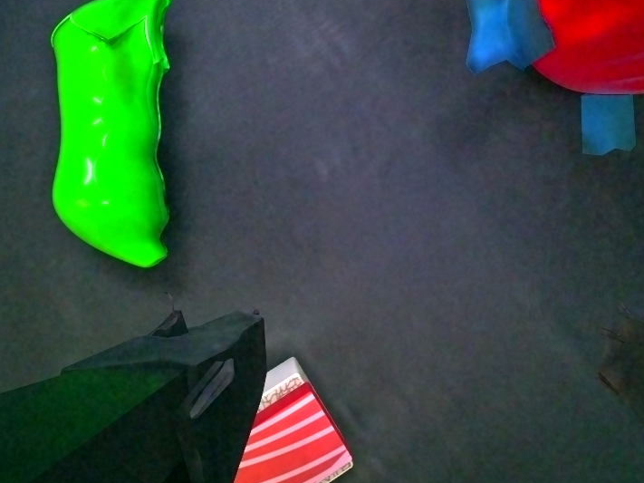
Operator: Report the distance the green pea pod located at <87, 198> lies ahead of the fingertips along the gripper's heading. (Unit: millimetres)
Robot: 59
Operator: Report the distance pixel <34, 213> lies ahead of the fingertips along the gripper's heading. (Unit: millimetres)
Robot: 88
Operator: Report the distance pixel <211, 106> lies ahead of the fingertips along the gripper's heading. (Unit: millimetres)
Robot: 111
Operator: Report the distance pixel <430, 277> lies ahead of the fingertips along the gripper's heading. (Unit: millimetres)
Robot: 101
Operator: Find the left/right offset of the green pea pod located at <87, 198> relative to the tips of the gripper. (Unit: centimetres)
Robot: left: 9
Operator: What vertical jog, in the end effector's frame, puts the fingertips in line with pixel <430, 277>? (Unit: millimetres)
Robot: down: 44
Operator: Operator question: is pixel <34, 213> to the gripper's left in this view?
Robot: Yep
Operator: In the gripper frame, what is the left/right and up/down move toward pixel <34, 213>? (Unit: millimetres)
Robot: left: 120 and down: 13
